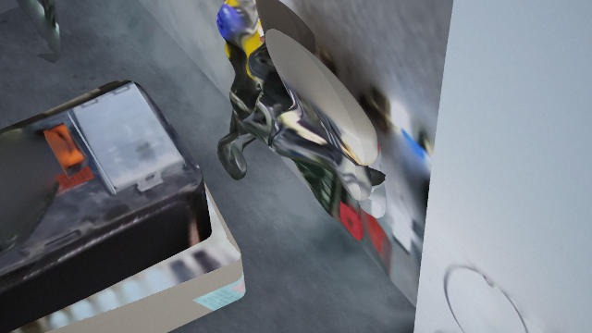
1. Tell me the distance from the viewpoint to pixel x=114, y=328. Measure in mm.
1181 mm
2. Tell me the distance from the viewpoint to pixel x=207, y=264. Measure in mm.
1199 mm
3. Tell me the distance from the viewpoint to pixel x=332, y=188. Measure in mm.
1204 mm
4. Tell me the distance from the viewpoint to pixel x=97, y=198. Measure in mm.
1125 mm
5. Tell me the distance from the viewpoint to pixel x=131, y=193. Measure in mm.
1129 mm
